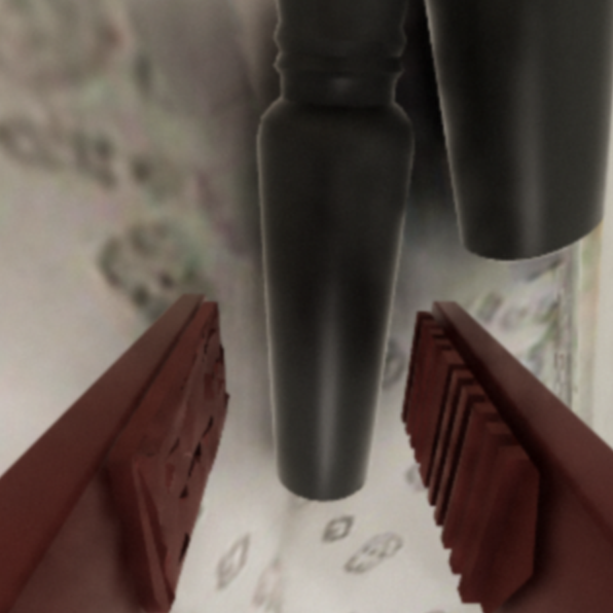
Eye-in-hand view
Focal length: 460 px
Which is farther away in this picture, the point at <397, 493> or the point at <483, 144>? point at <397, 493>
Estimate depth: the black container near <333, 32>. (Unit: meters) 0.065
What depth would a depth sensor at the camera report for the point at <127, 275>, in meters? 0.088
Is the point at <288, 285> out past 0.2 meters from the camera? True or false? false
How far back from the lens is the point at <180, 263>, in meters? 0.089
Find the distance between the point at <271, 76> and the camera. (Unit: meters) 0.081
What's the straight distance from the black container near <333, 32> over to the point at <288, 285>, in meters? 0.031
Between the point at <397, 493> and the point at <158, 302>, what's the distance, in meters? 0.089
